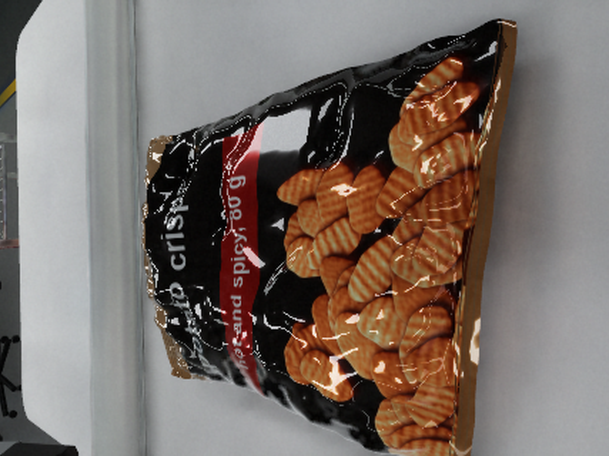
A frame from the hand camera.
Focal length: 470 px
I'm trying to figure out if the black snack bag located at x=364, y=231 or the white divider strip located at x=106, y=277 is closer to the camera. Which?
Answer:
black snack bag
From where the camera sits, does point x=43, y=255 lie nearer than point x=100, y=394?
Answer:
nope
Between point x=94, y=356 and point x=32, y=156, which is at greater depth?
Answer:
point x=32, y=156
